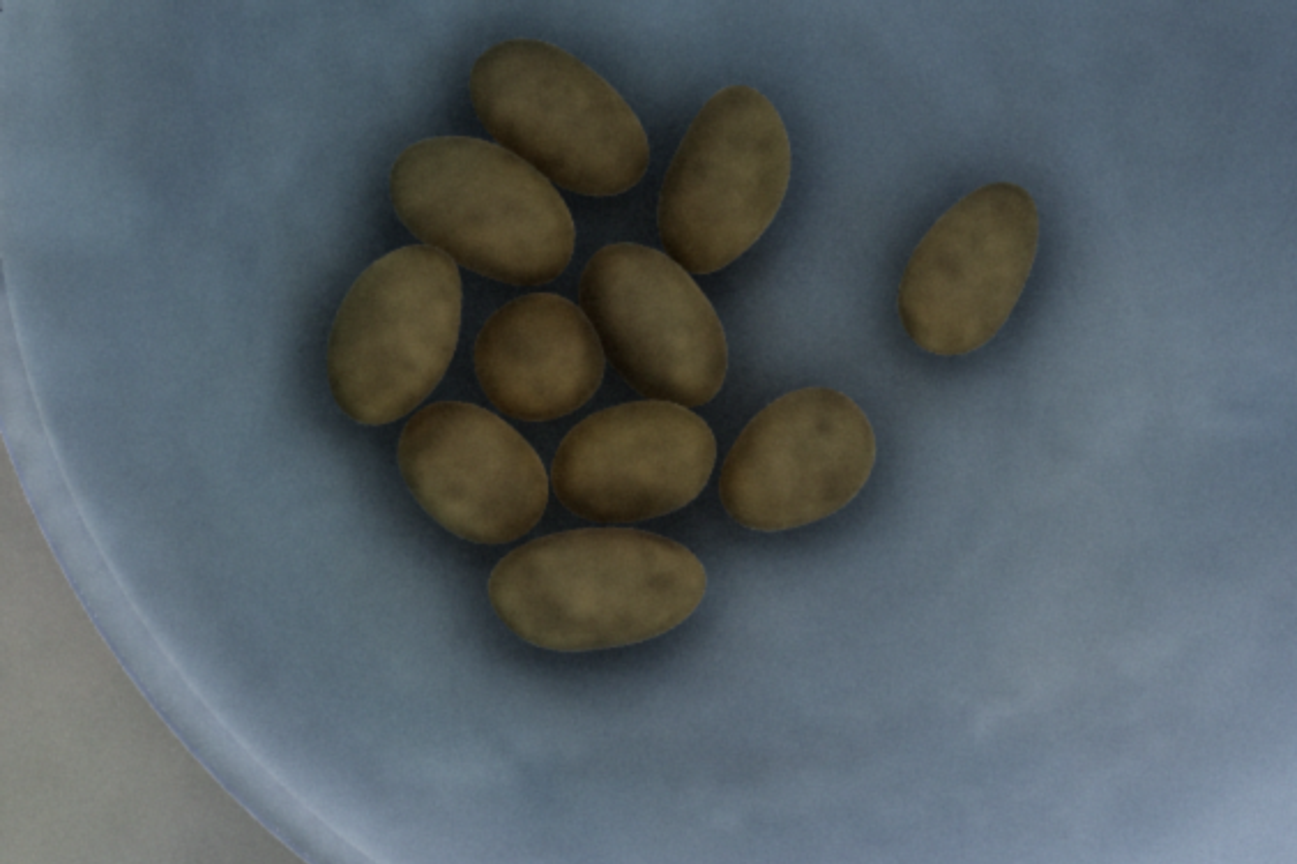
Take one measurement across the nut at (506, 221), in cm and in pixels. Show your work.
Real size ≈ 2.1 cm
Endpoints: (399, 154), (568, 260)
Apparent size = √((568 − 399)² + (260 − 154)²) = 199 px
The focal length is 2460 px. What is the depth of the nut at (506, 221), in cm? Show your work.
Distance from the camera = focal length × real size / apparent size = 2460 × 2.1 / 199 = 26.0 cm
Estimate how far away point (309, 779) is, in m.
0.21
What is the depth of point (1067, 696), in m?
0.26
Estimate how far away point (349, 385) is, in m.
0.25
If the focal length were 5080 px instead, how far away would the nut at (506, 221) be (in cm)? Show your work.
Distance from the camera = focal length × real size / apparent size = 5080 × 2.1 / 199 = 53.6 cm
